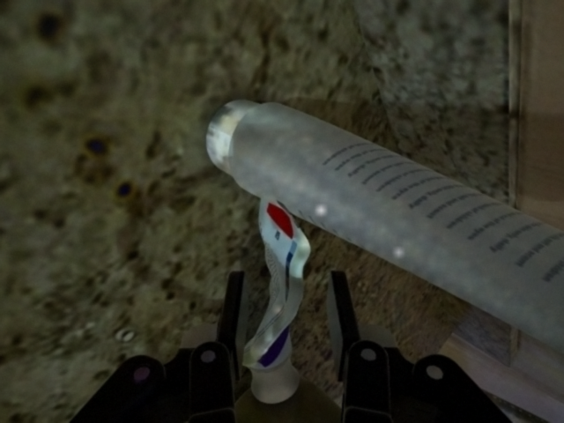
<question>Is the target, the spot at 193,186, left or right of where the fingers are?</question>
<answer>Left, judging by the image.</answer>
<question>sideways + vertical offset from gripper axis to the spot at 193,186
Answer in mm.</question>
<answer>Aligning the claw with the spot at 193,186 in the gripper frame takes 43 mm left and 32 mm up.</answer>
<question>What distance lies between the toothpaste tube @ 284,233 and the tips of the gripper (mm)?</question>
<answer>It's 22 mm.</answer>
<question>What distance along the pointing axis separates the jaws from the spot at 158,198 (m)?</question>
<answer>The spot at 158,198: 0.02 m.</answer>
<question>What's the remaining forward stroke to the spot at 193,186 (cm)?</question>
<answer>Still 3 cm.</answer>
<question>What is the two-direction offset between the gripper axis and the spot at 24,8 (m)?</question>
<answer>Aligning the claw with the spot at 24,8 in gripper coordinates takes 0.08 m left and 0.10 m up.</answer>
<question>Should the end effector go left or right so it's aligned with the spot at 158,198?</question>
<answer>Left, as far as I can tell.</answer>
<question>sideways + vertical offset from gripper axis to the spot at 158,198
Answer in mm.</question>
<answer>Move the gripper 56 mm left and 31 mm up.</answer>
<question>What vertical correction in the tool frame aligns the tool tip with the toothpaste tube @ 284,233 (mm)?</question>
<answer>It's 18 mm up.</answer>
